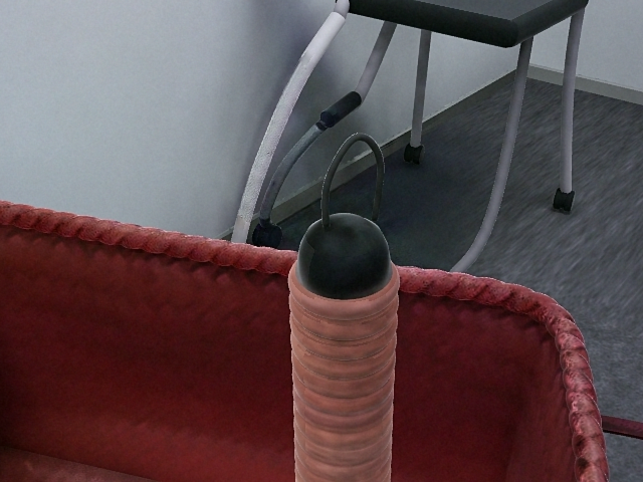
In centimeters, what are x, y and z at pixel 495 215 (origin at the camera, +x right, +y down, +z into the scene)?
(39.3, -5.8, 204.9)

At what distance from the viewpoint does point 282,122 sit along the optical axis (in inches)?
81.85

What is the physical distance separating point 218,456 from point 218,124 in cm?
159.6

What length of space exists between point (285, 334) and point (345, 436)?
27.0 cm

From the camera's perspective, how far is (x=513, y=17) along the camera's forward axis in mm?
1918

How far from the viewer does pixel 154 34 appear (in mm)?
1819

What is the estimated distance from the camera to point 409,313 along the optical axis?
0.485 m

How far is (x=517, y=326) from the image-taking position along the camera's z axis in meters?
0.471

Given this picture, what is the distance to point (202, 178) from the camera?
2099mm

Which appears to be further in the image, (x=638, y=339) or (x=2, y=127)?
(x=638, y=339)

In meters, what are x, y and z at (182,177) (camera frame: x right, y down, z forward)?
(-0.315, -0.144, 2.037)

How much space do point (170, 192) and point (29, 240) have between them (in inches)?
59.40

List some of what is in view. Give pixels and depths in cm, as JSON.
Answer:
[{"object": "broom", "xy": [351, 435], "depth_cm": 23.3}, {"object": "chair", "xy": [501, 32], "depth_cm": 189.7}]

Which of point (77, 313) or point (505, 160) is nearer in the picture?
point (77, 313)

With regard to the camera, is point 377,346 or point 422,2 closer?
point 377,346

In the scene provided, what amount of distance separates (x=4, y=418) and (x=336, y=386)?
422 mm

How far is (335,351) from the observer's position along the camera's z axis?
216mm

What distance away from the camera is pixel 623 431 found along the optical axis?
1.393ft
